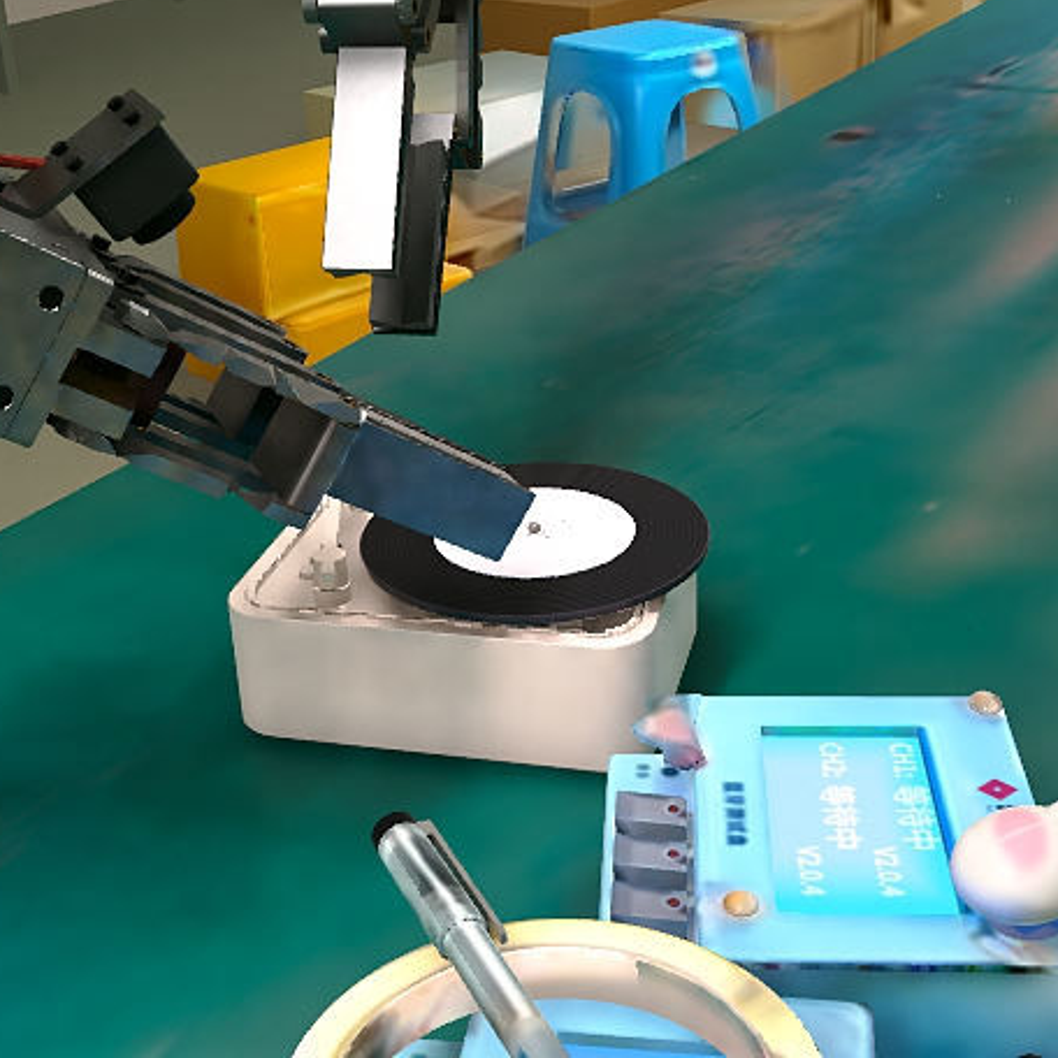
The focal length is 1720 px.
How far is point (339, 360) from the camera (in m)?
0.803
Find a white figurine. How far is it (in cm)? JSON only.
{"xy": [1033, 843], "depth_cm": 33.1}
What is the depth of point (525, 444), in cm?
70.4
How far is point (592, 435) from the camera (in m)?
0.710
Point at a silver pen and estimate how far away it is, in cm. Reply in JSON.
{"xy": [414, 861], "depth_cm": 33.7}
